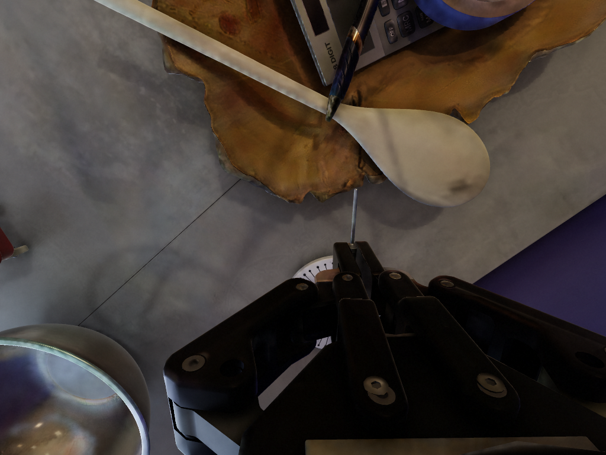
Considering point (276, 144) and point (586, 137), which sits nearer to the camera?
point (276, 144)

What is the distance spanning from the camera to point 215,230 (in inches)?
11.56

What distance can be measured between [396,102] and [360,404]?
217 millimetres

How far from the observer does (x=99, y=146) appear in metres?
0.27

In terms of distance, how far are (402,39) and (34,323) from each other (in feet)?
1.39

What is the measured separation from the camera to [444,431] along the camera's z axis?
0.07 meters

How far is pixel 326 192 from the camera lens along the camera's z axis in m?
0.23

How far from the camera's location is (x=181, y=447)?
85mm

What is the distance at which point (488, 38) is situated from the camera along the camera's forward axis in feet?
0.73

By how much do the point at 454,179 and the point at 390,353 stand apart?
187 mm

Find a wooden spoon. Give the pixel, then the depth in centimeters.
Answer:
(399,145), 22.1 centimeters

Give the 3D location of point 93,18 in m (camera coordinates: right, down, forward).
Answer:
(-0.159, -0.158, 0.241)

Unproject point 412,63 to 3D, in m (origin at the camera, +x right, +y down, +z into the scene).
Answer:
(0.080, -0.119, 0.232)

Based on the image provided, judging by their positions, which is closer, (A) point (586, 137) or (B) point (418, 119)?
(B) point (418, 119)

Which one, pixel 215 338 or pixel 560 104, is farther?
pixel 560 104

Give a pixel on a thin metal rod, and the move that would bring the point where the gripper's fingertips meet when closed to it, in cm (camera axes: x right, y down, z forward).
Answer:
(350, 244), offset (-0.1, -0.9, -0.7)

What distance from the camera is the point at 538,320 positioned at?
0.321ft

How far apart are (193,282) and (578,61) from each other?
1.244 ft

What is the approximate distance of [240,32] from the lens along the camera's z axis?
8.44 inches

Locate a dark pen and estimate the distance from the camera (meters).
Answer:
[347,71], 0.194 meters
